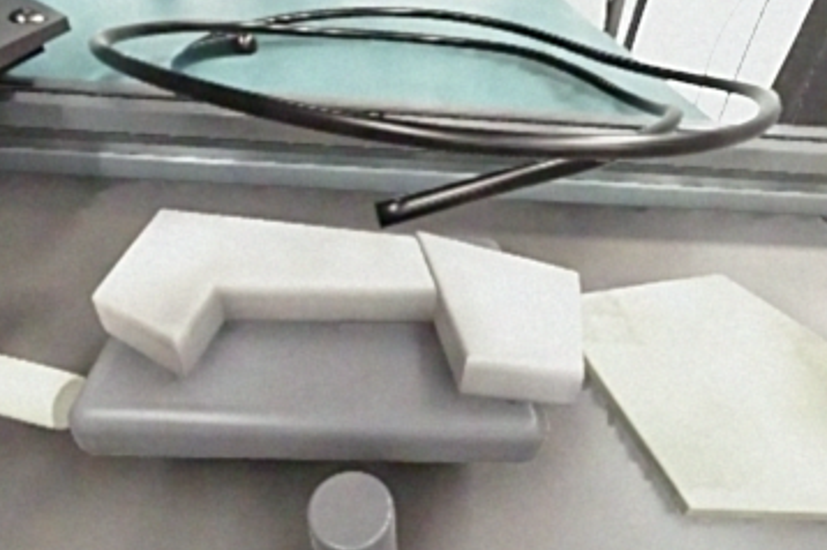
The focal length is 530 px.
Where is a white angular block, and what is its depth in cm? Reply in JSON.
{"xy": [197, 368], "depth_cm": 6.8}
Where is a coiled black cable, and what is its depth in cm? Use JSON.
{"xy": [652, 139], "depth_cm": 10.2}
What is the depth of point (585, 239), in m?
0.139
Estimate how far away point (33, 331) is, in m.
0.099
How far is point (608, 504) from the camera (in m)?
0.080
